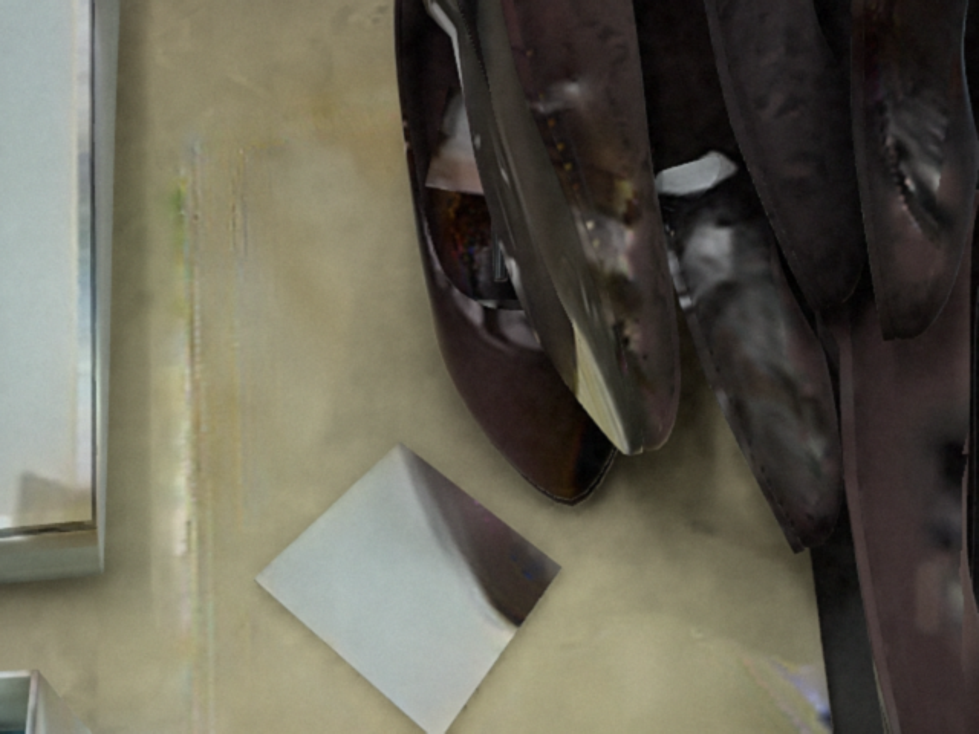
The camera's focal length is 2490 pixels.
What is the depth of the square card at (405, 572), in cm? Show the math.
Physical size ≈ 8.6 cm
Endpoints: (331, 506), (500, 655)
Size in pixels = √((500 − 331)² + (655 − 506)²) = 225 px
Distance = focal length × physical size / size in pixels = 2490 × 8.6 / 225 = 95.2 cm
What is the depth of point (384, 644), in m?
0.90
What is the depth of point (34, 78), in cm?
92.7
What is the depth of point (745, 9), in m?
0.85
